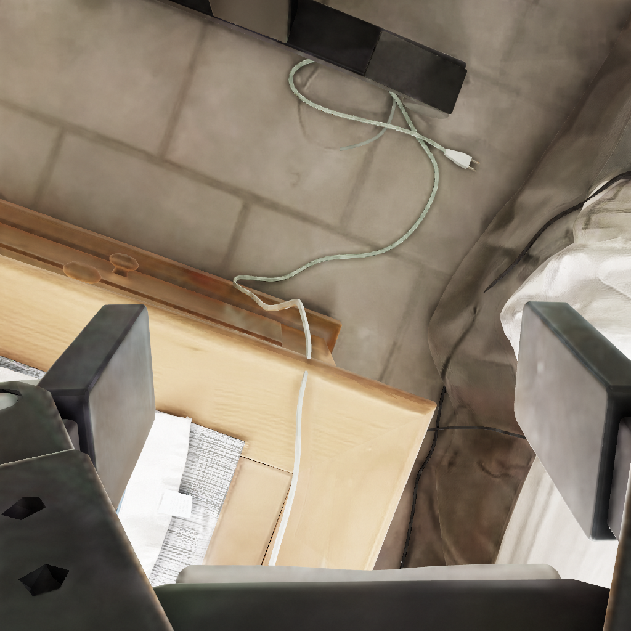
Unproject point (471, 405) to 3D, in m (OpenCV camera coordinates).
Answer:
(0.241, 0.138, 1.148)

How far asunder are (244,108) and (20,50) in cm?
34.4

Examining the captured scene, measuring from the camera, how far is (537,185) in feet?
3.567

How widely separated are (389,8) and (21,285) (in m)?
0.811

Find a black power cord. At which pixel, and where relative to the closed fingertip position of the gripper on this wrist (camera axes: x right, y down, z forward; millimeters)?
(492, 284), offset (242, -49, 901)

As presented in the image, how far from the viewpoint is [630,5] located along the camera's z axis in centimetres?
115.5

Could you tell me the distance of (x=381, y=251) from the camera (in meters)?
1.176

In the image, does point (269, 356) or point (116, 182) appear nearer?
point (269, 356)

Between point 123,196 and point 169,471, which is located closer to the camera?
point 169,471

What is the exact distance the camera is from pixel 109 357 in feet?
0.326

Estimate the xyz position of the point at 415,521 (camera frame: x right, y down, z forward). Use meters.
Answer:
(0.167, 0.343, 1.239)

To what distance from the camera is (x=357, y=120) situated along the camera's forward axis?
1115 millimetres

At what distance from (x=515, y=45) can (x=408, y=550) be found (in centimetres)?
83.2

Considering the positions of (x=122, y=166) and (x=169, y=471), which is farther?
(x=122, y=166)

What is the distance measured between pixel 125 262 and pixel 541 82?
0.704m

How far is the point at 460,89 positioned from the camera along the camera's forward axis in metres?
1.033

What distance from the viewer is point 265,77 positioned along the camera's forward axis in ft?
3.732

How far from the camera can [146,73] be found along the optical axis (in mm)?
1127
